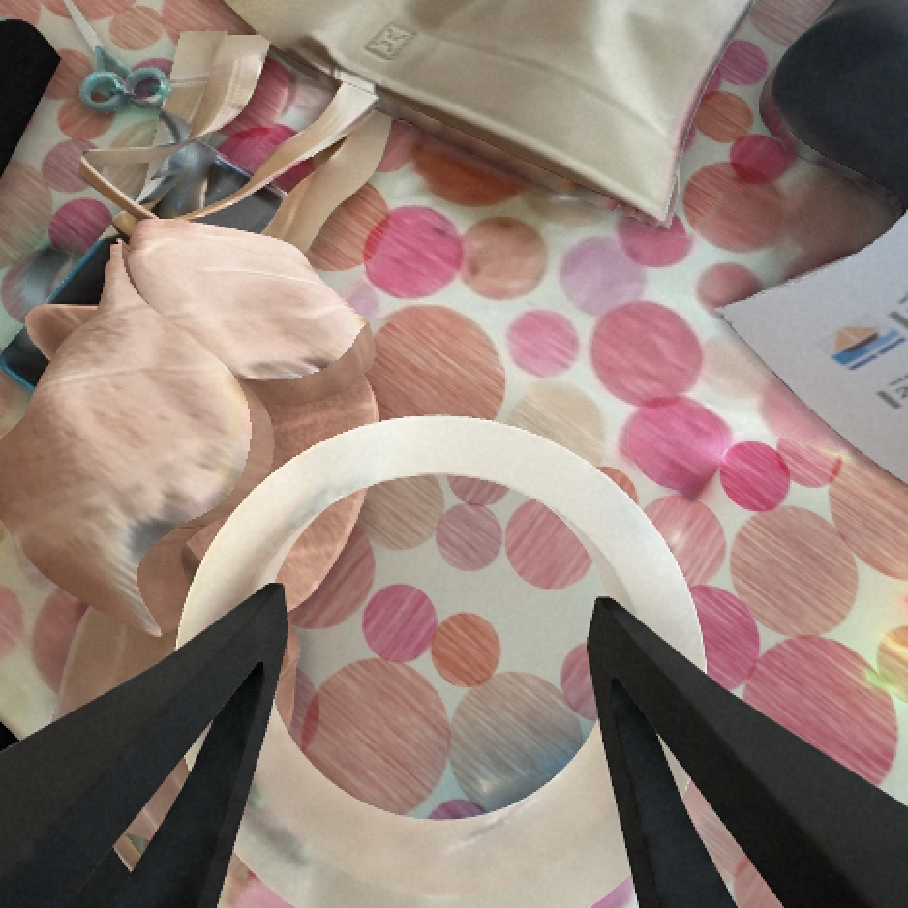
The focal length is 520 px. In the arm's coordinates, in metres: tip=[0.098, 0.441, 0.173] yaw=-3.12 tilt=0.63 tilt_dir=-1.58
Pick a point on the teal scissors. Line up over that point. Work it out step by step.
Teal scissors: pixel (93, 41)
Going straight down, the gripper lands at: (430, 563)
Offset right in the image ≈ -0.217 m
Offset up in the image ≈ 0.302 m
Image right, in the arm's axes = (cos(yaw), sin(yaw)) = (cos(-3.12), sin(-3.12)) = (-1.000, -0.022)
Image up, in the arm's axes = (-sin(yaw), cos(yaw)) = (0.022, -1.000)
Move = offset right × image right + offset up × image up = -0.217 × (-1.000, -0.022) + 0.302 × (0.022, -1.000) = (0.224, -0.297) m
Target = tip + move = (0.098, 0.441) + (0.224, -0.297) = (0.322, 0.144) m
Distance to move = √(0.224² + (-0.297)²) = 0.372 m
Lined up to begin with (within 0.02 m)? 0.372 ≥ 0.02, so no
